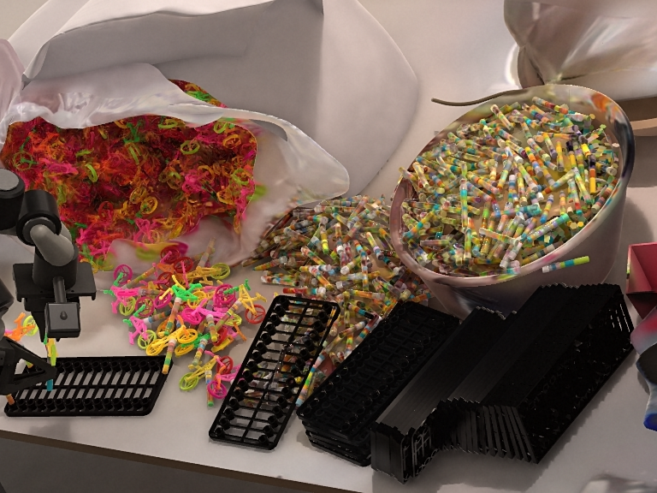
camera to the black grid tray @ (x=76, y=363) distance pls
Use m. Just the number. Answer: 3.97
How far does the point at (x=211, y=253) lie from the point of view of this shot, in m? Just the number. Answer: 4.06
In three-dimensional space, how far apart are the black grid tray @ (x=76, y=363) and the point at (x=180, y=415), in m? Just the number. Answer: 0.21
